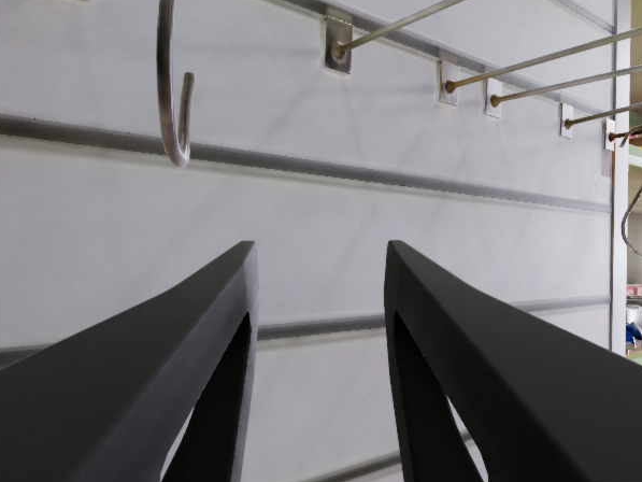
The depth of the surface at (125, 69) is 27.6cm.
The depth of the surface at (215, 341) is 7.1cm.
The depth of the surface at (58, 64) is 25.6cm.
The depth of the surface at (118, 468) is 4.1cm.
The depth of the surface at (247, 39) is 32.1cm.
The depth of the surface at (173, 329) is 5.9cm.
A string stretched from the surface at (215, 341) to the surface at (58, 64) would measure 23.4cm.
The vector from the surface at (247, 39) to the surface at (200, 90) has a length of 4.6cm.
